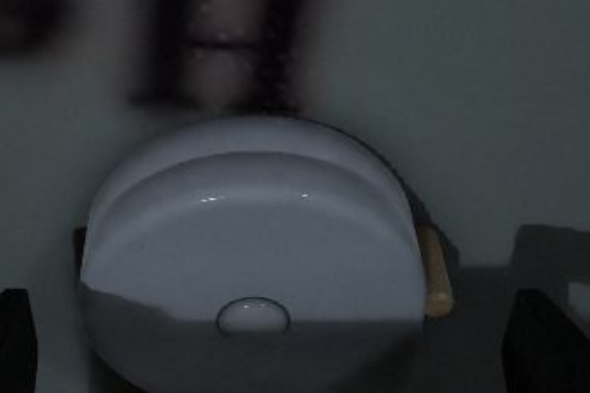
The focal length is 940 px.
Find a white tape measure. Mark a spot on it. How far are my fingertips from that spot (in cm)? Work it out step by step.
Where the fingertips would meet: at (270, 315), depth ≈ 13.1 cm
White tape measure: at (312, 229), depth ≈ 12.4 cm
Forward = object depth - fingertip depth = 12.4 - 13.1 = -0.7 cm
Right of the fingertips ≈ 0.5 cm
Down from the fingertips ≈ -1.3 cm
Distance = √(forward² + right² + down²) = √((-0.7)² + 0.5² + (-1.3)²) = 1.6 cm
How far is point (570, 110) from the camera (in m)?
0.134
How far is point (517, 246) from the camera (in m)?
0.152
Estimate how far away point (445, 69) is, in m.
0.130
